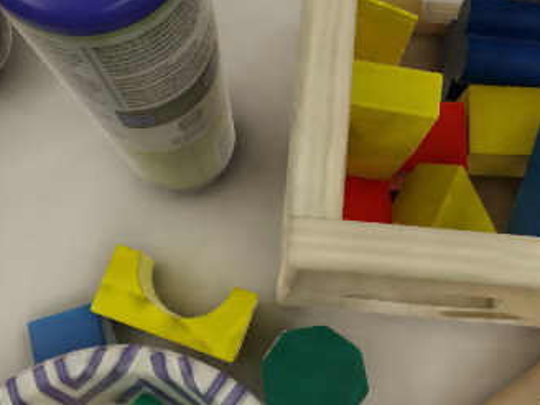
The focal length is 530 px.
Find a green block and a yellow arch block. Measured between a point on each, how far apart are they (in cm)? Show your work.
Green block: at (302, 379), depth ~ 19.9 cm
Yellow arch block: at (221, 328), depth ~ 21.2 cm
Offset in the image plane ~ 3.6 cm
Depth offset = 21.2 - 19.9 = 1.3 cm
Distance = sqrt(offset in the image plane**2 + depth offset**2) = sqrt(3.6**2 + 1.3**2) = 3.8 cm
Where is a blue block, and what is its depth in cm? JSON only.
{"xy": [499, 53], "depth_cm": 20.8}
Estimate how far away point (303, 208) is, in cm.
10.4
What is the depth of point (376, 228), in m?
0.10
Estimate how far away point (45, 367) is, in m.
0.20
